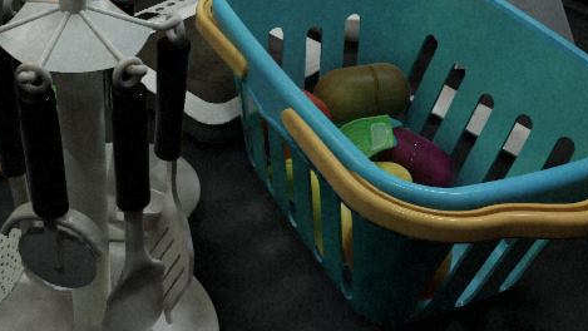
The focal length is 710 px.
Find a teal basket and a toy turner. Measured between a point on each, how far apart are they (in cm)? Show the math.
Teal basket: at (232, 19), depth ≈ 42.1 cm
Toy turner: at (141, 288), depth ≈ 33.3 cm
Difference in the image plane ≈ 15.0 cm
Depth difference = 42.1 - 33.3 = 8.8 cm
Total distance = √(difference in the image plane² + depth difference²) = √(15.0² + 8.8²) = 17.4 cm
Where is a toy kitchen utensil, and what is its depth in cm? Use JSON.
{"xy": [45, 241], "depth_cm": 30.6}
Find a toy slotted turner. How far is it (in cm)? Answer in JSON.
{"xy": [171, 248], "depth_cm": 37.5}
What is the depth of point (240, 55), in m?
0.406
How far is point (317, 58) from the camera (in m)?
0.576
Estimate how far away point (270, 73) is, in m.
0.379
